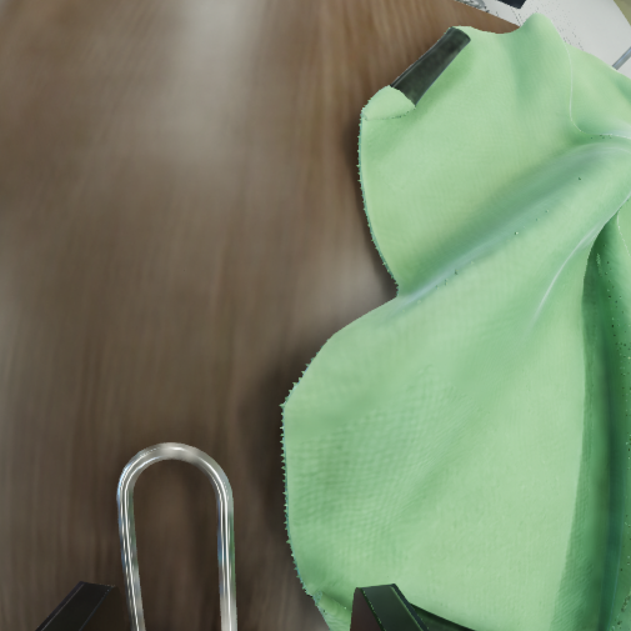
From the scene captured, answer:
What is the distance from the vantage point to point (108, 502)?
8.3cm

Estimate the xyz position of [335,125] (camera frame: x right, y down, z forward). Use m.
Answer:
(0.007, -0.057, 0.115)

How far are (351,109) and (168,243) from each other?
0.070 metres

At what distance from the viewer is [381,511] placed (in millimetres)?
87

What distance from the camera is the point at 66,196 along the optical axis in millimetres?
97

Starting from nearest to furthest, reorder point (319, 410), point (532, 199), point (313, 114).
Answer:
point (319, 410), point (532, 199), point (313, 114)

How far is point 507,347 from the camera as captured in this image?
0.293 feet

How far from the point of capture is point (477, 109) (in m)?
0.123

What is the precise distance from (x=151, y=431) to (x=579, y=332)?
12.9 centimetres

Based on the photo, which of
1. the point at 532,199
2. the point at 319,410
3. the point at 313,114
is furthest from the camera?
the point at 313,114

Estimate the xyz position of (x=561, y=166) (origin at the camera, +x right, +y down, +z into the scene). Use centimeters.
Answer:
(7.5, -4.5, 10.3)

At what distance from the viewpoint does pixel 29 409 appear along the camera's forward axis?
84 mm

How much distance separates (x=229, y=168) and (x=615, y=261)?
0.398 ft

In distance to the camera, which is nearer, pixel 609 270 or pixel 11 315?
pixel 11 315

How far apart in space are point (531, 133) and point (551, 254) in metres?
0.071

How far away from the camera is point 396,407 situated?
7.4 cm

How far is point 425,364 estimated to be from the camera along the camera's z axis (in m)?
0.074

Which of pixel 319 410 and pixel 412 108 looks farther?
pixel 412 108

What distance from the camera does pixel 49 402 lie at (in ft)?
0.281

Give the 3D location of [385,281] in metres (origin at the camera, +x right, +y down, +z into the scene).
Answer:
(0.019, -0.009, 0.107)

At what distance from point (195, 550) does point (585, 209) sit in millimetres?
124

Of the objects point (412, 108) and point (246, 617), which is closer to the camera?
point (246, 617)

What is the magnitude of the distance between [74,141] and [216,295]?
0.067m
